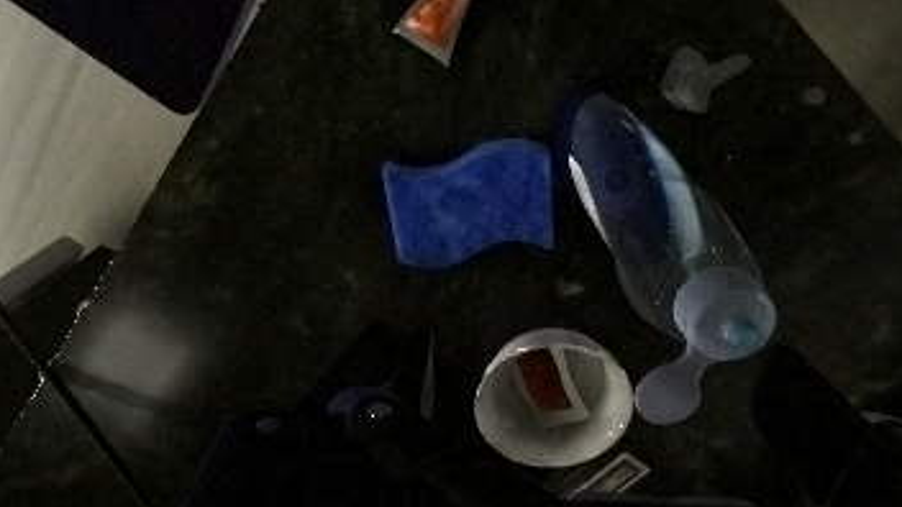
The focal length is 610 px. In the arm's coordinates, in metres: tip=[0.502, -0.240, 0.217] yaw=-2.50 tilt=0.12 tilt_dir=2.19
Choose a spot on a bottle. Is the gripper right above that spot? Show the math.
Bottle: at (644, 193)
Where the gripper would land: (532, 125)
Error right in the picture ≈ 0.031 m
Error up in the picture ≈ 0.018 m (as if seen from straight overhead; perspective puts the point's pixel below the landing spot)
Picture right, in the arm's axes = (cos(yaw), sin(yaw)) = (cos(-2.50), sin(-2.50)) = (-0.801, -0.598)
Picture up, in the arm's axes = (-sin(yaw), cos(yaw)) = (0.598, -0.801)
Move = error right × picture right + error up × picture up = 0.031 × (-0.801, -0.598) + 0.018 × (0.598, -0.801) = (-0.014, -0.033) m
Goal = tip + move = (0.502, -0.240) + (-0.014, -0.033) = (0.488, -0.273) m
Length of the move = √((-0.014)² + (-0.033)²) = 0.036 m
Lined up (within 0.02 m)? 0.036 ≥ 0.02, so no
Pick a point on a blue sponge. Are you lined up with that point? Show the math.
Blue sponge: at (483, 216)
Where the gripper would land: (532, 125)
Error right in the picture ≈ -0.029 m
Error up in the picture ≈ -0.058 m
Picture right, in the arm's axes = (cos(yaw), sin(yaw)) = (cos(-2.50), sin(-2.50)) = (-0.801, -0.598)
Picture up, in the arm's axes = (-sin(yaw), cos(yaw)) = (0.598, -0.801)
Move = error right × picture right + error up × picture up = -0.029 × (-0.801, -0.598) + (-0.058) × (0.598, -0.801) = (-0.011, 0.064) m
Goal = tip + move = (0.502, -0.240) + (-0.011, 0.064) = (0.491, -0.176) m
Length of the move = √((-0.011)² + 0.064²) = 0.065 m
Lined up (within 0.02 m)? 0.065 ≥ 0.02, so no
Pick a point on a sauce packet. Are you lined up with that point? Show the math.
Sauce packet: at (547, 393)
Where the gripper would land: (532, 125)
Error right in the picture ≈ 0.033 m
Error up in the picture ≈ -0.212 m
Picture right, in the arm's axes = (cos(yaw), sin(yaw)) = (cos(-2.50), sin(-2.50)) = (-0.801, -0.598)
Picture up, in the arm's axes = (-sin(yaw), cos(yaw)) = (0.598, -0.801)
Move = error right × picture right + error up × picture up = 0.033 × (-0.801, -0.598) + (-0.212) × (0.598, -0.801) = (-0.153, 0.150) m
Goal = tip + move = (0.502, -0.240) + (-0.153, 0.150) = (0.349, -0.090) m
Length of the move = √((-0.153)² + 0.150²) = 0.214 m
Lined up (within 0.02 m)? 0.214 ≥ 0.02, so no
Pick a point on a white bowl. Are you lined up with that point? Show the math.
White bowl: at (500, 390)
Where the gripper would land: (532, 125)
Error right in the picture ≈ -0.004 m
Error up in the picture ≈ -0.211 m
Picture right, in the arm's axes = (cos(yaw), sin(yaw)) = (cos(-2.50), sin(-2.50)) = (-0.801, -0.598)
Picture up, in the arm's axes = (-sin(yaw), cos(yaw)) = (0.598, -0.801)
Move = error right × picture right + error up × picture up = -0.004 × (-0.801, -0.598) + (-0.211) × (0.598, -0.801) = (-0.123, 0.171) m
Goal = tip + move = (0.502, -0.240) + (-0.123, 0.171) = (0.379, -0.069) m
Length of the move = √((-0.123)² + 0.171²) = 0.211 m
Lined up (within 0.02 m)? 0.211 ≥ 0.02, so no
